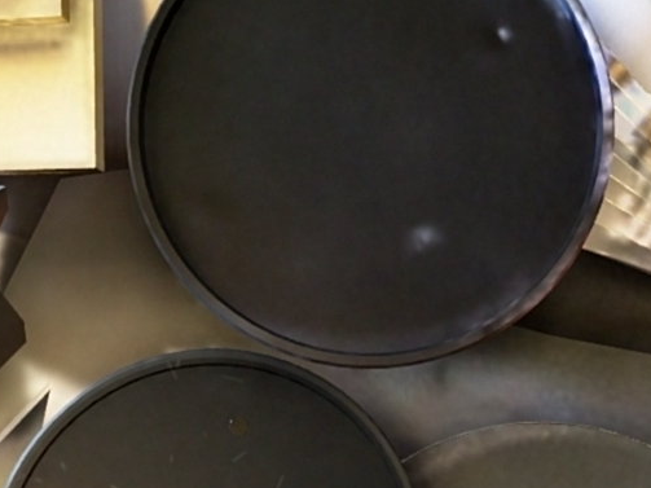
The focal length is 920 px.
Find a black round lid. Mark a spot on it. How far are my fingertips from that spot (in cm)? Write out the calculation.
Where the fingertips would meet: at (379, 228), depth ≈ 13.0 cm
Black round lid: at (359, 96), depth ≈ 14.7 cm
Ahead = object depth - fingertip depth = 14.7 - 13.0 = 1.7 cm
Right of the fingertips ≈ -0.3 cm
Down from the fingertips ≈ -2.3 cm
Total distance = √(ahead² + right² + down²) = √(1.7² + (-0.3)² + (-2.3)²) = 2.9 cm
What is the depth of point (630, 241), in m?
0.175
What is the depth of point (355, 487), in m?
0.161
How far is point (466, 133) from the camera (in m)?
0.146
